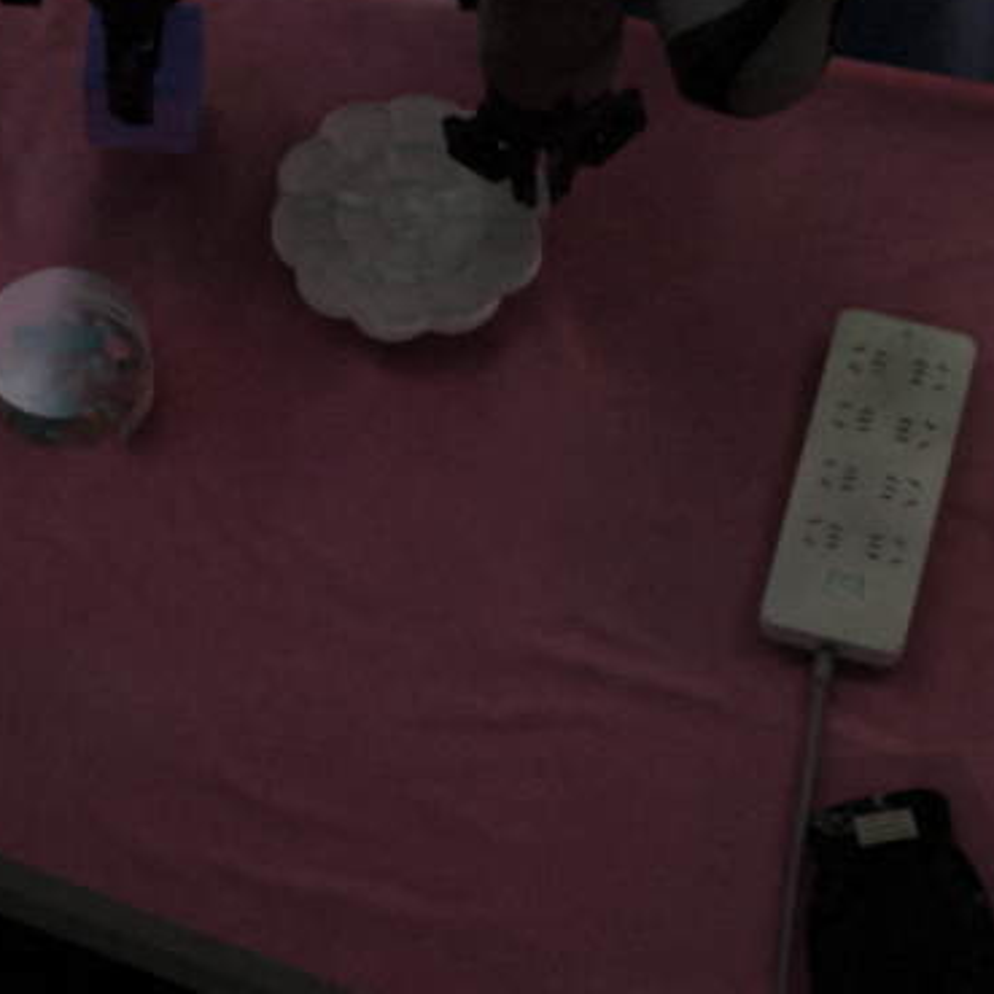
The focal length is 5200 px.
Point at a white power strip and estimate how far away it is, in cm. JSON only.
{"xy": [849, 548], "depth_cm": 320.7}
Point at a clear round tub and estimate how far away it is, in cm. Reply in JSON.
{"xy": [74, 443], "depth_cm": 324.9}
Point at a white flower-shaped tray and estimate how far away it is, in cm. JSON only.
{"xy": [365, 192], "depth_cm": 332.3}
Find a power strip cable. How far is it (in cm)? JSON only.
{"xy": [820, 669], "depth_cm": 317.9}
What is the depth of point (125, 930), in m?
2.03
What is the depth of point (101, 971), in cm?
208.8
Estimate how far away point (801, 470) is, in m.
3.23
